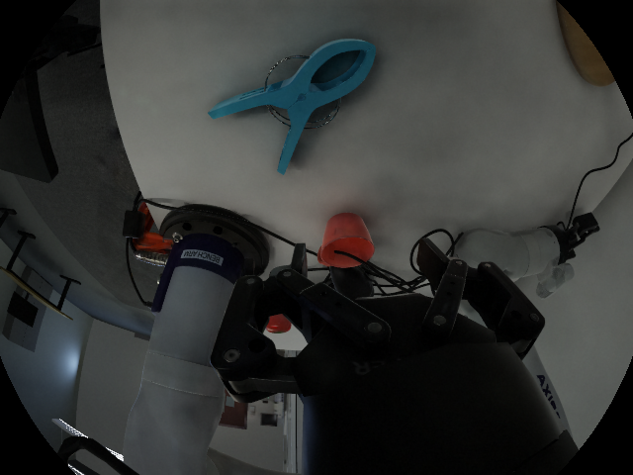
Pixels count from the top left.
> Estimate depth: the blue plastic clamp seen at (292,89). In cm, please. A rough figure will do. Number only.
13
> How far off is point (403,433) from the blue plastic clamp seen at (292,89) in cm? A rough figure will do. Number only.
17
> Point (406,341) to point (316,11), how far in cm? A rough figure will do. Number only.
19
> how much further is point (105,99) than point (456,294) from the cam
In cm, please. A rough figure will do. Number only.
55
> Point (302,304) — depth in cm? A rough figure will do. Number only.
10
> How much further from the camera does point (406,341) appear to be than point (403,433) in cm? A rough figure will do. Number only.
5
> Say the depth of point (316,11). In cm, please. A rough figure will do. Number only.
10
